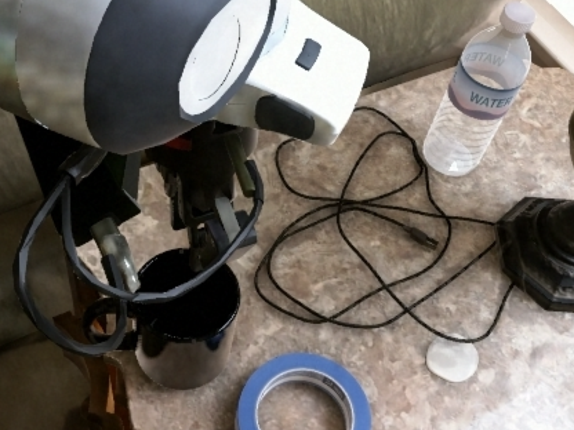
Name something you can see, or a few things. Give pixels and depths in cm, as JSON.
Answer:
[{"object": "water bottle", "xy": [485, 97], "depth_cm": 68.2}, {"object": "black cable", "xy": [411, 232], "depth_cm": 71.9}]

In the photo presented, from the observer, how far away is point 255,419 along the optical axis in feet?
1.870

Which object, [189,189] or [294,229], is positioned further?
[294,229]

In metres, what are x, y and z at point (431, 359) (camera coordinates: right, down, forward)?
(0.128, 0.128, 0.647)

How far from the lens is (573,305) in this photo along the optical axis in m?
0.691

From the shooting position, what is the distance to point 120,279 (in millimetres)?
329

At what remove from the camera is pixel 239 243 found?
346 mm

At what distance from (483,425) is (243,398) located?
0.689ft

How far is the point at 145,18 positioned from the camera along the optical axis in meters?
0.225

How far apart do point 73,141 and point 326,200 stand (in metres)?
0.394

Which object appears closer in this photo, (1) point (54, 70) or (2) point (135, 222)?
(1) point (54, 70)

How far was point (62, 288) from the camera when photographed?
1.127 m

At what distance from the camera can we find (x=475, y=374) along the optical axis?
2.130 ft

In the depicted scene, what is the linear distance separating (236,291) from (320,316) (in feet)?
0.413

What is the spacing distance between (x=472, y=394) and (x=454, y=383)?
0.018m

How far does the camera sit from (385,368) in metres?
0.640

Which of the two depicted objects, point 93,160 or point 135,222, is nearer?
point 93,160

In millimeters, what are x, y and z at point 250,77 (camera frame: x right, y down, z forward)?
(-17, -65, 349)
